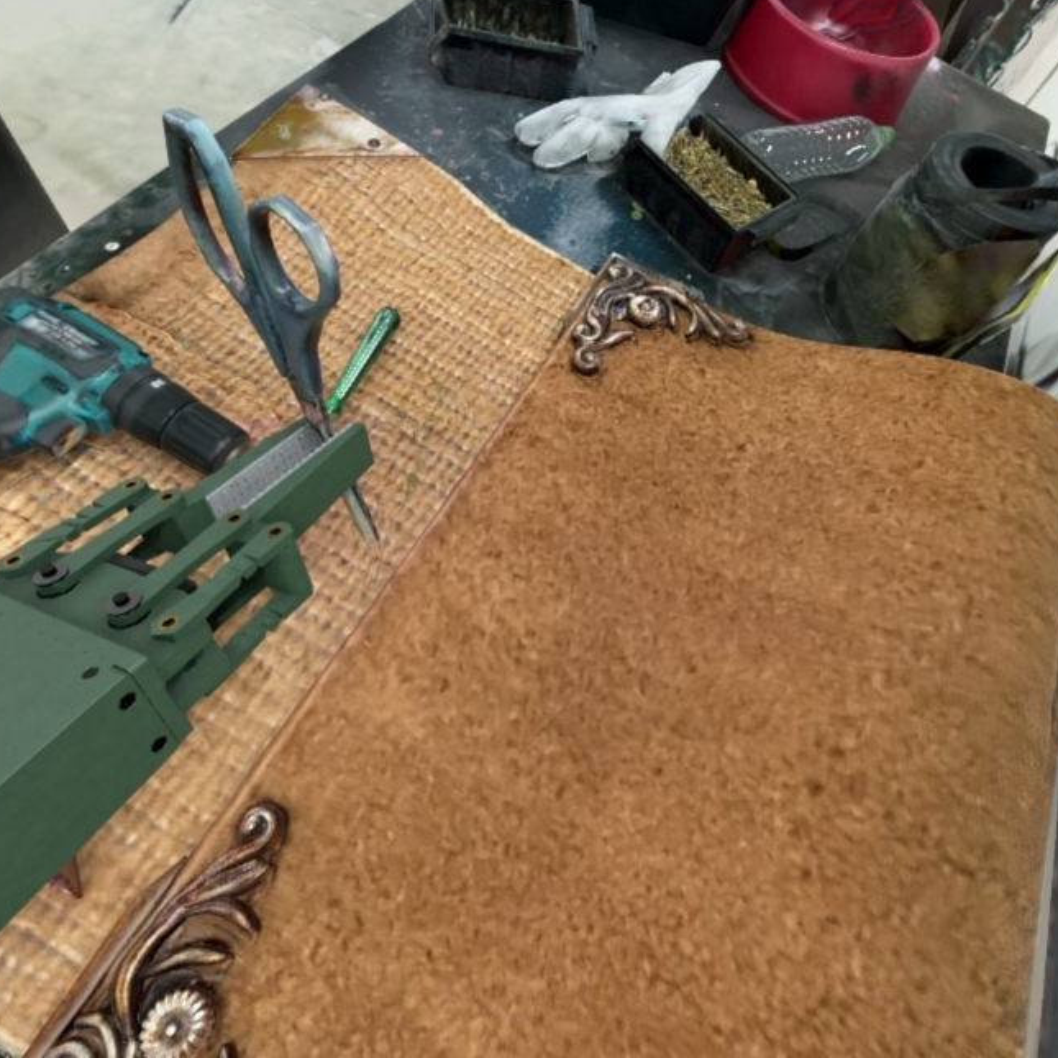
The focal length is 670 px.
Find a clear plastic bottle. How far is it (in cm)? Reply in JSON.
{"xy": [809, 141], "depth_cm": 76.6}
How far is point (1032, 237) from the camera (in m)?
0.567
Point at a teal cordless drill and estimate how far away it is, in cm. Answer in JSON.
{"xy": [33, 360], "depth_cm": 42.4}
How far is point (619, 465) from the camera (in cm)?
51.1
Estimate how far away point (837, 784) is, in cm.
35.7
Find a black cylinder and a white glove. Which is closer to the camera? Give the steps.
Black cylinder: at (935, 230), depth ≈ 58.5 cm
White glove: at (556, 127), depth ≈ 72.1 cm
Comparison: 58.5 < 72.1
Answer: black cylinder
